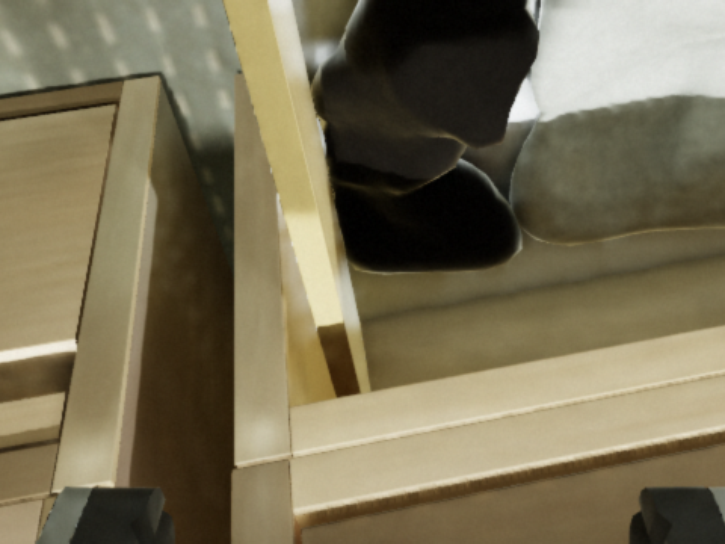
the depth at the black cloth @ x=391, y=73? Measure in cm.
31 cm.
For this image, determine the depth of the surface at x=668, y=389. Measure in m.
0.25 m.
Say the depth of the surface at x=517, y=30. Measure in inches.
12 in.
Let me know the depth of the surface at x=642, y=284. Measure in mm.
499 mm.
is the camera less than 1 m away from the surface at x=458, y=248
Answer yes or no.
Yes.
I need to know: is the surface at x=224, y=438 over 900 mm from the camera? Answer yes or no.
No.
